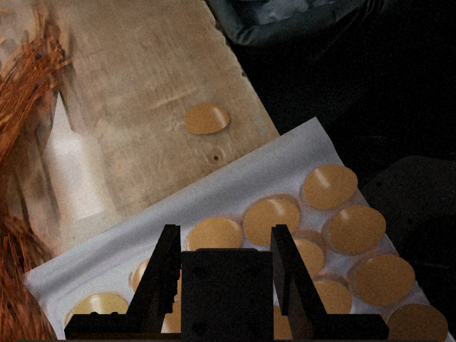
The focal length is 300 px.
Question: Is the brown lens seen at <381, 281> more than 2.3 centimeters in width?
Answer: yep

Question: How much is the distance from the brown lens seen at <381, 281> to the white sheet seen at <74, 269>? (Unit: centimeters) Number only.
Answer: 24.9

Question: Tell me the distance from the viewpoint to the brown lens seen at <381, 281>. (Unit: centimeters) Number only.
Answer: 24.4

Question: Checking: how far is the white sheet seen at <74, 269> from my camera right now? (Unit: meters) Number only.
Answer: 0.249

